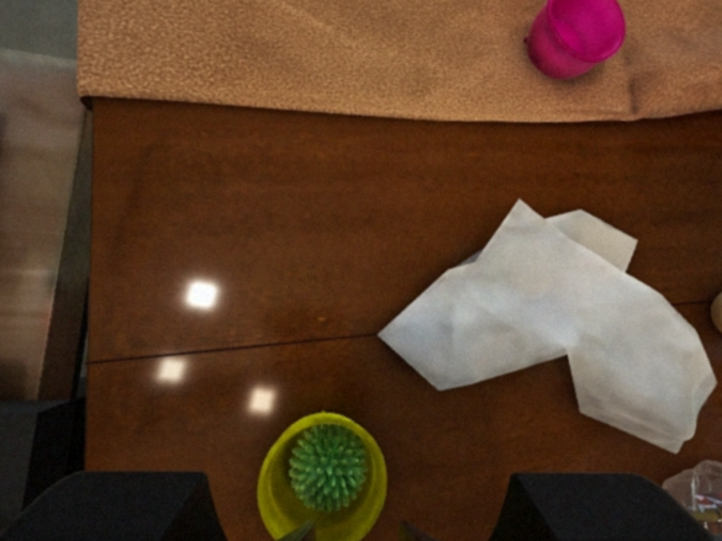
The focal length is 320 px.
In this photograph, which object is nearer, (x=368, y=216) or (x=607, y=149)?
(x=368, y=216)

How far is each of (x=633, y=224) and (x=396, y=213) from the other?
186mm

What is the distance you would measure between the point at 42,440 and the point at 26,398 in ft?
0.12

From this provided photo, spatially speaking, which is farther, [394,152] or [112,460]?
[394,152]

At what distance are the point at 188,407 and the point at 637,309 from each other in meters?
0.26

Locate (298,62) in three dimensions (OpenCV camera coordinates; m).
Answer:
(-0.041, -0.136, 0.209)

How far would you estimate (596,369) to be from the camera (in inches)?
7.52

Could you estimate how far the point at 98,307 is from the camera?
17.6cm

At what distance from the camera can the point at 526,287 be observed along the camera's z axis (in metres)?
0.21

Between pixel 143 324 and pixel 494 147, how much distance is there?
0.25 meters

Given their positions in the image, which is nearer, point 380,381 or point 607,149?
point 380,381

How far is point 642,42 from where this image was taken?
0.25m

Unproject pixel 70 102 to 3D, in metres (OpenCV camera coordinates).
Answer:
(-0.202, -0.117, 0.225)

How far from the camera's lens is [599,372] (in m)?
0.19

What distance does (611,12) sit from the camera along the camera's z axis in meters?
0.22

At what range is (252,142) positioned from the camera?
20.3 centimetres

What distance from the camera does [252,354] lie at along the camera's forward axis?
0.610 feet
